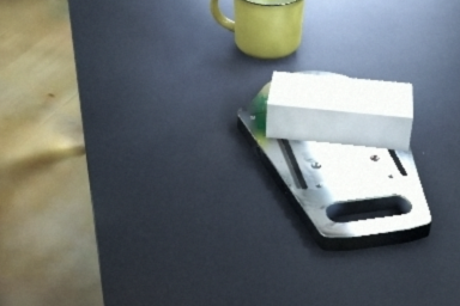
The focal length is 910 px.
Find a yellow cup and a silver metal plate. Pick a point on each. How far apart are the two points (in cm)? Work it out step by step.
Yellow cup: pixel (264, 32), depth: about 113.1 cm
Silver metal plate: pixel (294, 165), depth: about 97.3 cm
Difference in the image plane: about 15.0 cm
Depth difference = 113.1 - 97.3 = 15.8 cm
Straight-line distance = sqrt(difference in the image plane^2 + depth difference^2) = sqrt(15.0^2 + 15.8^2) = 21.8 cm
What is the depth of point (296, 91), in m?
0.99
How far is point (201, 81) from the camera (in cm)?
112.1
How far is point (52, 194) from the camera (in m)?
2.05
